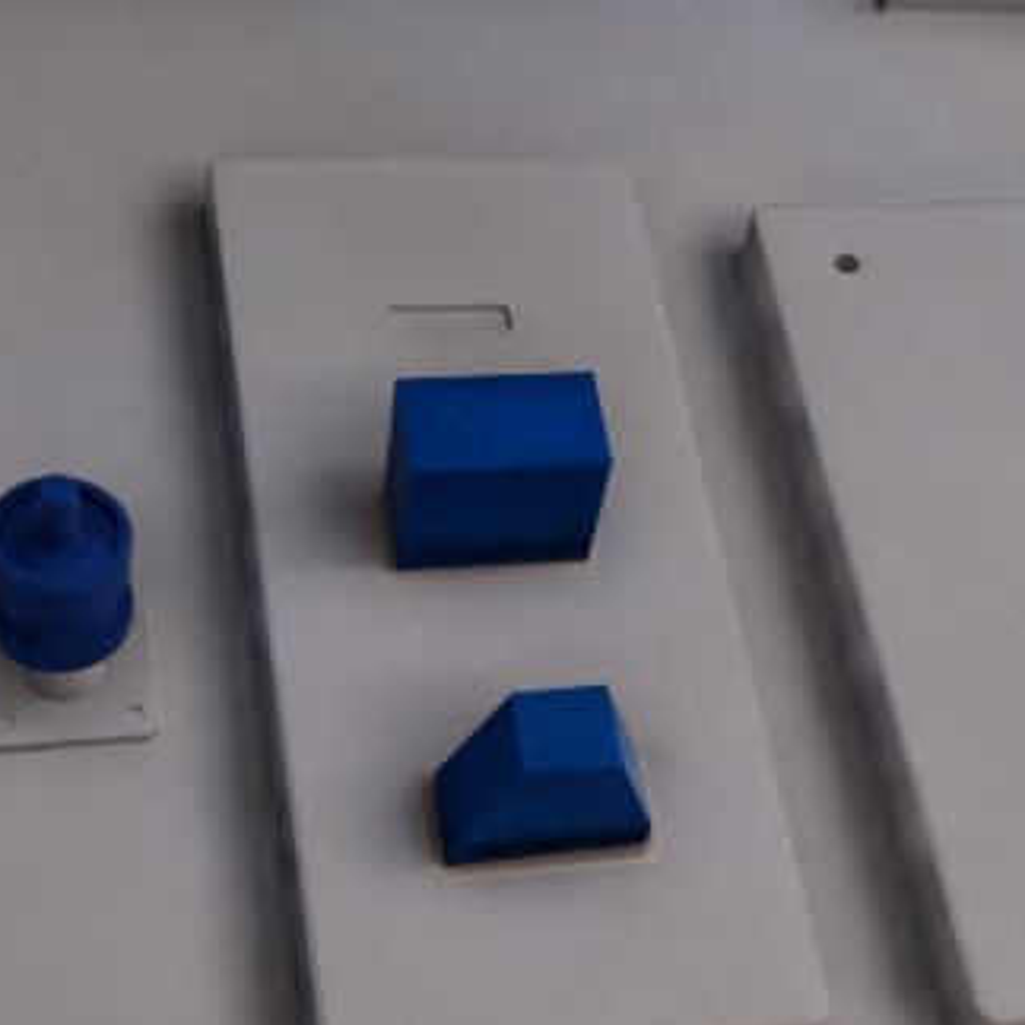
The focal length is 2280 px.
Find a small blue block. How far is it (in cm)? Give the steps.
Position in the image: (572, 737)
Endpoints: (434, 785), (637, 761)
Apparent span = √((637 - 434)² + (785 - 761)²) = 204 px
Actual span ≈ 2.0 cm
Distance from the camera = focal length · actual span / apparent span = 2280 · 2.0 / 204 = 22.4 cm
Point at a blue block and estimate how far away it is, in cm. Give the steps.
Position in the image: (452, 502)
Endpoints: (493, 375), (502, 564)
Apparent span = √((502 - 493)² + (564 - 375)²) = 189 px
Actual span ≈ 2.1 cm
Distance from the camera = focal length · actual span / apparent span = 2280 · 2.1 / 189 = 25.3 cm
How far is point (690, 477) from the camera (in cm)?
25.7
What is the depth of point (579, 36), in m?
0.304
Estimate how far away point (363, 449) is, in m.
0.249
